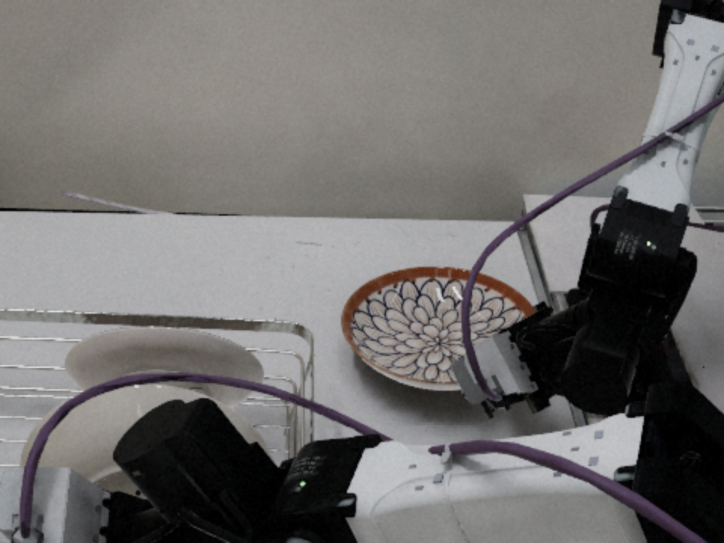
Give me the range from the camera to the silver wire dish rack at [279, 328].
about 3.9 ft
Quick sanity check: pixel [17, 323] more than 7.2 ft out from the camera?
no
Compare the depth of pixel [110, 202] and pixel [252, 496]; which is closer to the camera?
pixel [252, 496]
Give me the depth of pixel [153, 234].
about 4.8 ft
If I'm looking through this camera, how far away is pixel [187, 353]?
about 3.6 ft
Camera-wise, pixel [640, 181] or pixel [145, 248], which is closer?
pixel [640, 181]
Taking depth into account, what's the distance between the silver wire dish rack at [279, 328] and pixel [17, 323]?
about 1.0 ft
